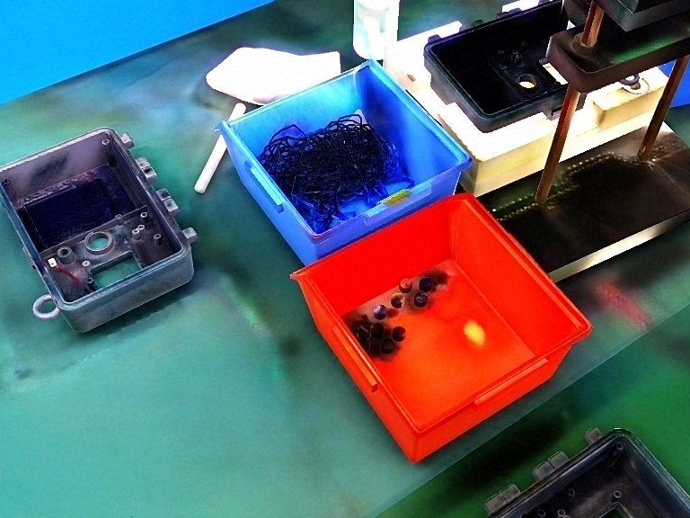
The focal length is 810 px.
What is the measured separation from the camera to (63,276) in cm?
56.6

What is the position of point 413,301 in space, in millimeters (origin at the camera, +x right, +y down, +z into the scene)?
(47, 29, 553)

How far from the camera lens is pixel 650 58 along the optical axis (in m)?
0.479

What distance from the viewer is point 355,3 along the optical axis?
2.186 ft

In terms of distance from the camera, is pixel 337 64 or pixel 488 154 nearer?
pixel 488 154

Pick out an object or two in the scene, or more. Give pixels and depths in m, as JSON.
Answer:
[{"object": "dark grey housing", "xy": [68, 192], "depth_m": 0.609}, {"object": "white thin stick", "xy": [219, 146], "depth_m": 0.631}, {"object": "red bin", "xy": [491, 308], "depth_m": 0.550}]

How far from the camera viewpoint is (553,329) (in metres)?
0.496

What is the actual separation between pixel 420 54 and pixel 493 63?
64mm

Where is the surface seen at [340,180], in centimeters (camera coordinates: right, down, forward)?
(-0.4, -5.8, 60.2)

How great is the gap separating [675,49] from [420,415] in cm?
27.3

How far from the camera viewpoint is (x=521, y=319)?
52.4 centimetres

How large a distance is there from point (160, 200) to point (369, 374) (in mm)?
207

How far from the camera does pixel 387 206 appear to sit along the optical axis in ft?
1.707

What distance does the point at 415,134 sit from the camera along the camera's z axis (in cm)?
58.6

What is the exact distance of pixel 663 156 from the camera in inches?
24.03

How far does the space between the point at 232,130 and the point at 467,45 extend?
198 mm

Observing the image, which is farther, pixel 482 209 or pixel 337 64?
pixel 337 64

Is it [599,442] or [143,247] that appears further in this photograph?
[143,247]
